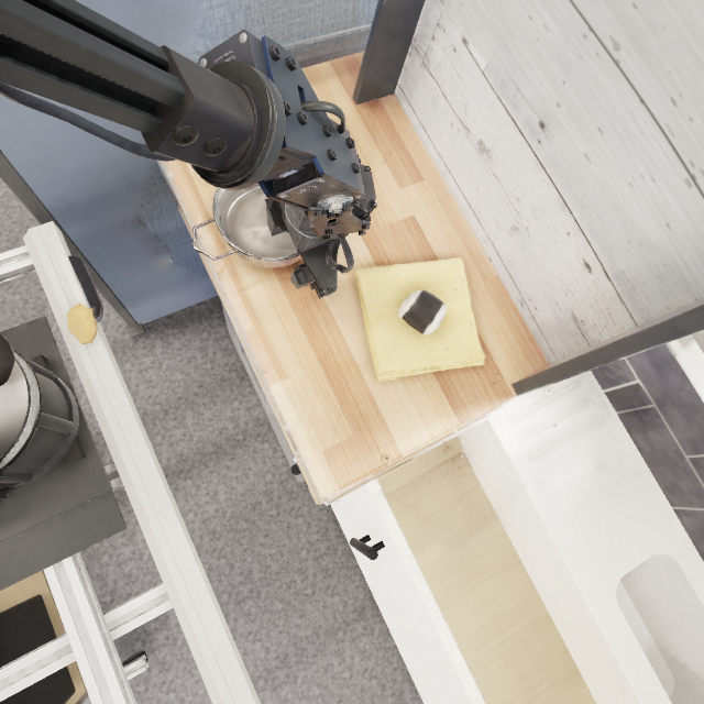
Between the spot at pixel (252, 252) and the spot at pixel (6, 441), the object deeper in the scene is the spot at pixel (252, 252).
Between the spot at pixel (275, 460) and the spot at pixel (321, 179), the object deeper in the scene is the spot at pixel (275, 460).
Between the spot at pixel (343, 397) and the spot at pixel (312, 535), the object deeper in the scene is the spot at pixel (312, 535).
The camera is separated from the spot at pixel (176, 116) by 16.2 cm.
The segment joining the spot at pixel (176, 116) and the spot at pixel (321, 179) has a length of 8.0 cm.
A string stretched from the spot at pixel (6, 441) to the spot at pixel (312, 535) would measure 74.9 cm.
